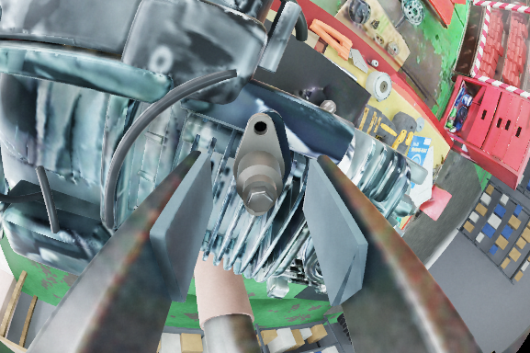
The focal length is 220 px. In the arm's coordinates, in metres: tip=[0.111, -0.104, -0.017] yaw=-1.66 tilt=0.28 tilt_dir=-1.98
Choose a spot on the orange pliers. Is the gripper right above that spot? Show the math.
Orange pliers: pixel (316, 27)
Going straight down, the gripper lands at: (250, 167)
Offset right in the picture ≈ 0.219 m
Offset up in the picture ≈ 0.120 m
Picture right, in the arm's axes = (cos(yaw), sin(yaw)) = (cos(-1.66), sin(-1.66)) = (-0.089, -0.996)
Picture up, in the arm's axes = (-sin(yaw), cos(yaw)) = (0.996, -0.089)
Move = offset right · picture right + offset up · picture up = 0.219 · (-0.089, -0.996) + 0.120 · (0.996, -0.089) = (0.100, -0.229) m
New position = tip + move = (0.111, -0.104) + (0.100, -0.229) = (0.211, -0.333) m
Length of the move = √(0.100² + (-0.229)²) = 0.250 m
Lined up (within 0.02 m)? 0.250 ≥ 0.02, so no
